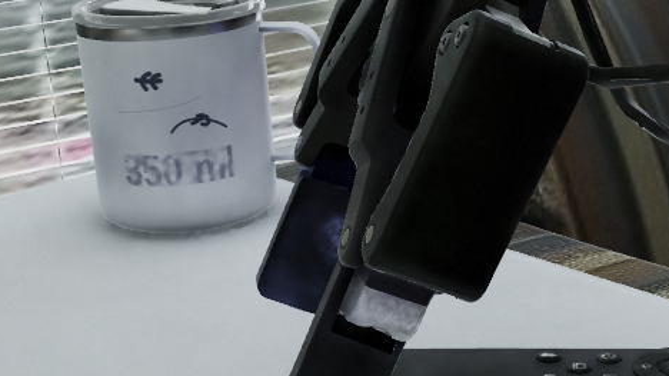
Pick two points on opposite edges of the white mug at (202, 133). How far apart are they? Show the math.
Real size ≈ 9.8 cm
Edges: (196, 24), (209, 230)
Apparent size = sqrt((209 - 196)^2 + (230 - 24)^2) = 206 px
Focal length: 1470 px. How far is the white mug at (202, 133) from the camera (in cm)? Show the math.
Depth = focal length * real size / apparent size = 1470 * 9.8 / 206 = 69.9 cm
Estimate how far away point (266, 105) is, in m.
0.717
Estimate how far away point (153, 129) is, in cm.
68.4
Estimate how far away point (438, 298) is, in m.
0.608
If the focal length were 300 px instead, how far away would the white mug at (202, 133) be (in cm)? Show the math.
Depth = focal length * real size / apparent size = 300 * 9.8 / 206 = 14.3 cm
